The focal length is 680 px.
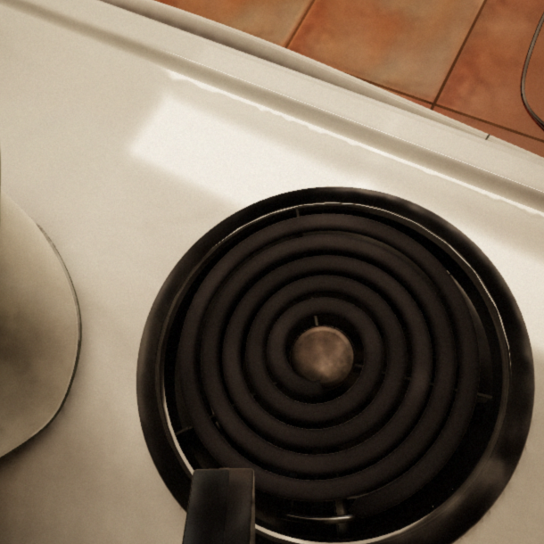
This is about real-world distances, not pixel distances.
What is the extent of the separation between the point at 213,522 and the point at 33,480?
245 mm

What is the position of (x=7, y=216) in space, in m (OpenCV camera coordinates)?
(-0.114, -0.024, 0.294)

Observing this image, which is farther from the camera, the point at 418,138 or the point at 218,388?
the point at 418,138

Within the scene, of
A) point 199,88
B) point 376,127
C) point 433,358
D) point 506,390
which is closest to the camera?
point 506,390

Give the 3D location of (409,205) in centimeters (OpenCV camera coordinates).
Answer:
(7.1, -3.4, 35.3)

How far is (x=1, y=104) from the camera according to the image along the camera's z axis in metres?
0.41

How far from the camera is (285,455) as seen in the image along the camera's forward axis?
0.31m

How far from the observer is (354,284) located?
1.083 ft

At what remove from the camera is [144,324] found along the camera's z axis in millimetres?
352

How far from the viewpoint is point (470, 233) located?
348mm

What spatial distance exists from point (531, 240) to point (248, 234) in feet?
0.47

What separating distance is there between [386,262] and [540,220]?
85mm

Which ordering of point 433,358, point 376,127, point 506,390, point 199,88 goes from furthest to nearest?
1. point 199,88
2. point 376,127
3. point 433,358
4. point 506,390

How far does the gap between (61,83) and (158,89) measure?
0.204 feet

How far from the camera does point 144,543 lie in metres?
0.31

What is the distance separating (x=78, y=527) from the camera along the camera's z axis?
12.60 inches

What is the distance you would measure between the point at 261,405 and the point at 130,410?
6.6 centimetres

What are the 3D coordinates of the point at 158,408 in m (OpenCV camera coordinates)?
(-0.055, 0.066, 0.329)

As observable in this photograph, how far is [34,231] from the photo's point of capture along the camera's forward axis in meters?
0.34

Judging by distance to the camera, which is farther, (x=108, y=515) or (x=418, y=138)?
(x=418, y=138)

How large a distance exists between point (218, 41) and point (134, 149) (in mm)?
147

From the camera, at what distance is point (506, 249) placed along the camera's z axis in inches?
13.47
